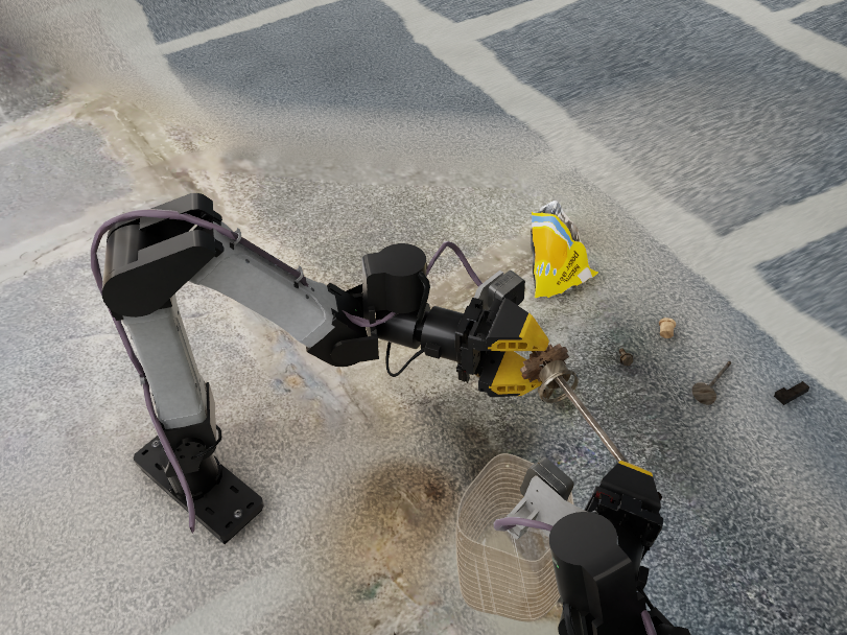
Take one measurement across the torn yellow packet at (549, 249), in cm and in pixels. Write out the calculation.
Physical size ≈ 13.2 cm
Edge pixels: (532, 212), (569, 290)
Apparent size = √((569 − 532)² + (290 − 212)²) = 86 px
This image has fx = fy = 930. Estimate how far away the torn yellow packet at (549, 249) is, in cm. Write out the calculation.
Distance = focal length × physical size ÷ apparent size = 930 × 13.2 ÷ 86 = 142.7 cm
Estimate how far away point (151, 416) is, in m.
1.088
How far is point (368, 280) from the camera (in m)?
1.041
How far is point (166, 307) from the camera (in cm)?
98.5
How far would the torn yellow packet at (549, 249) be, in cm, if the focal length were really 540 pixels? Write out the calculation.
Distance = focal length × physical size ÷ apparent size = 540 × 13.2 ÷ 86 = 82.9 cm
